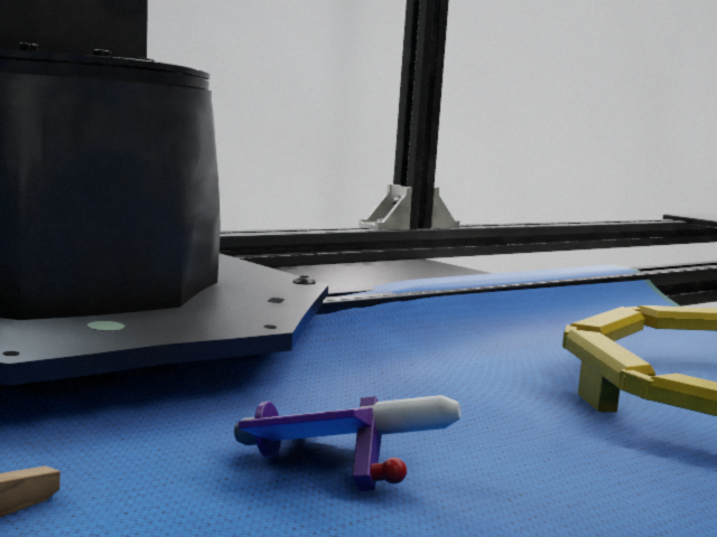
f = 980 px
**How long would a straight line from the point at (40, 402) to the vane at (365, 425) be, in centimeters? Use a full sentence.**
A straight line from the point at (40, 402) to the vane at (365, 425) would be 10 cm long.

**What depth does the camera see the ring at (598, 374) at, in centimeters? Tell me briefly.**
The depth at the ring at (598, 374) is 31 cm.

**Which object lies further away from the lens, the point at (356, 516) or the point at (31, 190)? Use a full sentence.**
In terms of distance to the camera, between the point at (356, 516) and the point at (31, 190) the larger belongs to the point at (31, 190).

**What's the extra depth of the point at (350, 298) beyond the vane at (365, 425), in centimeters? Use a full sentence.**
The difference in camera distance, the point at (350, 298) minus the vane at (365, 425), is 14 cm.

